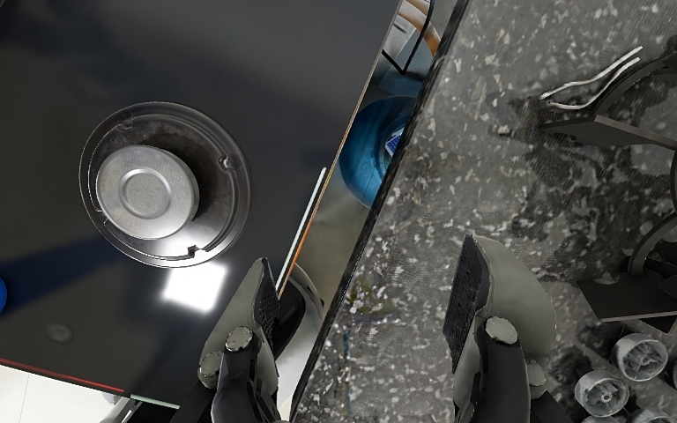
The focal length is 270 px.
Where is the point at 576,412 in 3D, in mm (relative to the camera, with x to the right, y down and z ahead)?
(245, 207, 273)

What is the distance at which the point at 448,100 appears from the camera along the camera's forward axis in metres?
0.209

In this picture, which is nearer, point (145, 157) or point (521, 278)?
point (521, 278)

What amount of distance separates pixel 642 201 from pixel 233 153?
0.359 metres

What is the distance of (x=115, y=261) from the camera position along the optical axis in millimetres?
251

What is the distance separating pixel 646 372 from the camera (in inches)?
9.60

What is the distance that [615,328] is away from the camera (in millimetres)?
255

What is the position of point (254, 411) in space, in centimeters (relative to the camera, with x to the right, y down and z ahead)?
(-1.9, 4.6, 6.1)

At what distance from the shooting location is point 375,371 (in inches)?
10.01

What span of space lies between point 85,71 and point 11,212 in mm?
146

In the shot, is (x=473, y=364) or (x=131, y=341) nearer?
(x=473, y=364)

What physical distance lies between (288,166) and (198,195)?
0.078m

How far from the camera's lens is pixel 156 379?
276mm

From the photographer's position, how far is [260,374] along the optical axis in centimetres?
8.6

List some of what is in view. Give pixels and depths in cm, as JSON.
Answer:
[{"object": "small grey burner cap", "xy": [149, 198], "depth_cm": 20.9}, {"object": "thin pale curved strands", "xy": [617, 62], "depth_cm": 20.4}, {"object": "grey upturned stove knob", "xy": [641, 353], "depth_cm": 23.8}, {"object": "pan support", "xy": [631, 290], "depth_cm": 21.3}]

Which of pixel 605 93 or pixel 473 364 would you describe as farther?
pixel 605 93

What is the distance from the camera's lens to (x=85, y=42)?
0.215 metres

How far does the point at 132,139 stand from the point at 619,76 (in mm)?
397
